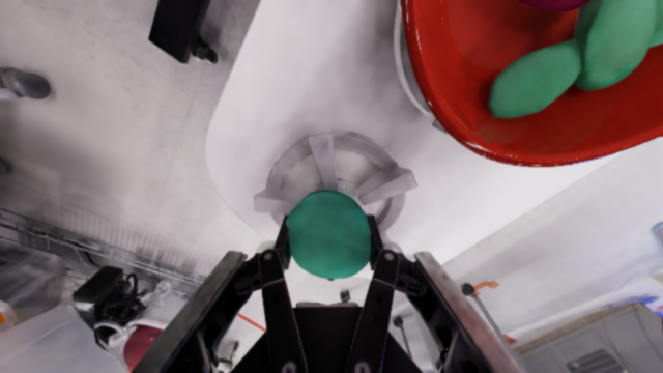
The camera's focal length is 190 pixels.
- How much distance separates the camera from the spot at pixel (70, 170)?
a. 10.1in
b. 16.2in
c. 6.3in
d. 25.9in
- d
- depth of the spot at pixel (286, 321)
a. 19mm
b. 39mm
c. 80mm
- c
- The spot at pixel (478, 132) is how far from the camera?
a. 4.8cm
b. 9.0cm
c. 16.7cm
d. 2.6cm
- b
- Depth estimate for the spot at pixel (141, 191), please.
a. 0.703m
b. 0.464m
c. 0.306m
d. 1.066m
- a
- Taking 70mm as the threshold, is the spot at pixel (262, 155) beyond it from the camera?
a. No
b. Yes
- b
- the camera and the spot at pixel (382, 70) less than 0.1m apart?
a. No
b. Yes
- a
